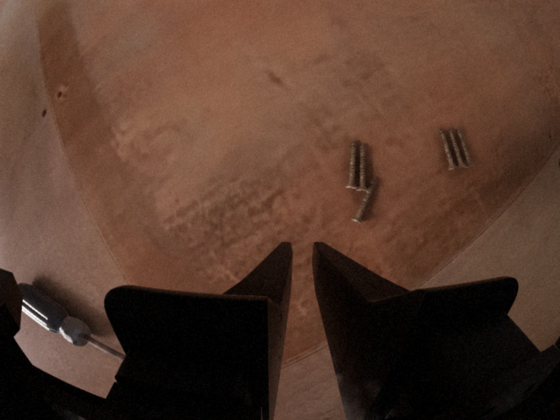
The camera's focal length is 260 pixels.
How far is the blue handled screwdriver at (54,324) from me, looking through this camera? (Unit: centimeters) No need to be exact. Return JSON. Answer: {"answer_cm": 14}
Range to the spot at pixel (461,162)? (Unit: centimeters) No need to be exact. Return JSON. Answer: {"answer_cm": 14}
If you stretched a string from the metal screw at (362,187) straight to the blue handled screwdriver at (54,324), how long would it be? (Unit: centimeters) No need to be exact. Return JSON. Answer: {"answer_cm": 26}
